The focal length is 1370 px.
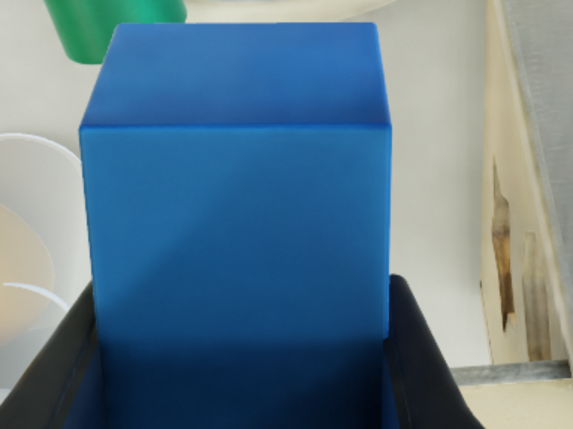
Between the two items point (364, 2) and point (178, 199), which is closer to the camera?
point (178, 199)

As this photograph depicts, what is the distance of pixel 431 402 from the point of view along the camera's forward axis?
127 millimetres

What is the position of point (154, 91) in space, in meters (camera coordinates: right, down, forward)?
(-0.013, -0.012, 0.136)

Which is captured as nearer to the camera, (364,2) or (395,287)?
(395,287)

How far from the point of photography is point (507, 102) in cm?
31.7

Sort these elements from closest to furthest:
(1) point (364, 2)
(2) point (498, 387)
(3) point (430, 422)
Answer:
(3) point (430, 422), (2) point (498, 387), (1) point (364, 2)

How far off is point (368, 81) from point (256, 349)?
29 millimetres

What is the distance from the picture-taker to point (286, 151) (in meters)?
0.129

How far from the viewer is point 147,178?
0.130 m

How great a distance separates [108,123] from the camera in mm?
129

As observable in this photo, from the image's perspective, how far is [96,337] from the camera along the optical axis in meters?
0.140

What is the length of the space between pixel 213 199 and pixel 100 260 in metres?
0.013

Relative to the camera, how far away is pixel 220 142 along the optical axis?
129mm

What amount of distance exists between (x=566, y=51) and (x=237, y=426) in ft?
0.587

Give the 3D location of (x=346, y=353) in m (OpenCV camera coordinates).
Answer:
(0.006, 0.014, 0.139)

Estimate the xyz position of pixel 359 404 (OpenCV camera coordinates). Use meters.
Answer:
(0.008, 0.020, 0.142)

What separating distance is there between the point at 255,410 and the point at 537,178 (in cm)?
14.5

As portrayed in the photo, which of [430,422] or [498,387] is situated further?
[498,387]

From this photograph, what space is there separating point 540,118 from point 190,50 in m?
0.152

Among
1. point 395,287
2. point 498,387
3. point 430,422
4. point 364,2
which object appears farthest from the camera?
point 364,2

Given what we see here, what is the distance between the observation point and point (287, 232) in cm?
13.3

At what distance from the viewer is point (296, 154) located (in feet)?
0.424
